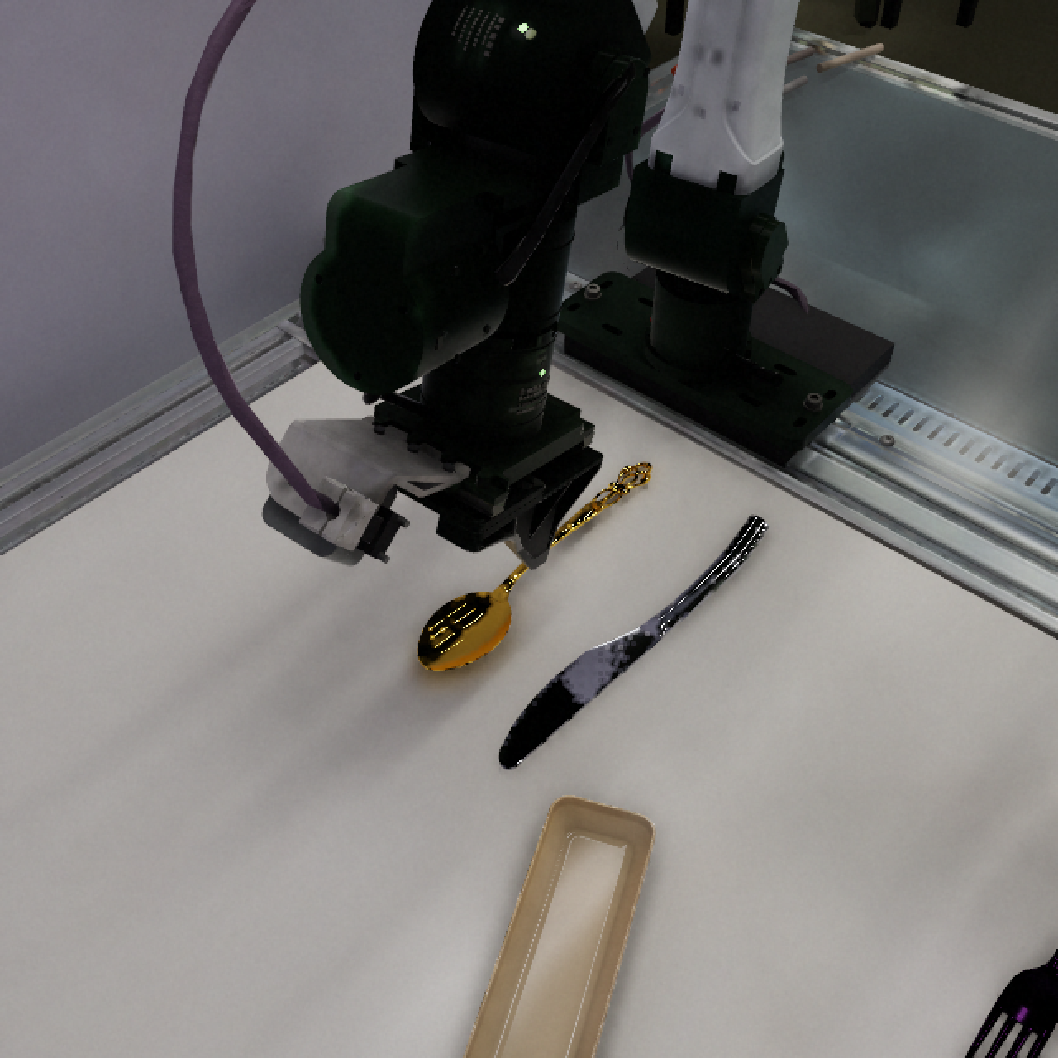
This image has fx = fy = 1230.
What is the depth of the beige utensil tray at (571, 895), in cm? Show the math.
True size ~ 5.0 cm
Edge pixels: (510, 921), (621, 958)
Size in pixels = sqrt((621 - 510)**2 + (958 - 921)**2) = 117 px
Distance = focal length * true size / size in pixels = 1230 * 5.0 / 117 = 52.6 cm
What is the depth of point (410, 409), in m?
0.543
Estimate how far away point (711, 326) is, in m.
0.752
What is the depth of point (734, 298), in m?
0.745
